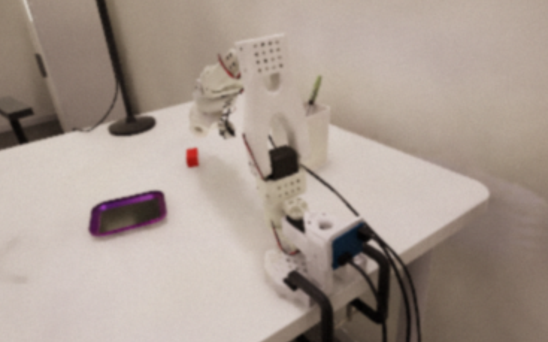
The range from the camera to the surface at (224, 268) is 0.45 m.
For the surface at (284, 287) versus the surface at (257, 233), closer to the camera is the surface at (284, 287).
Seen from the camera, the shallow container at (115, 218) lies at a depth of 0.55 m.
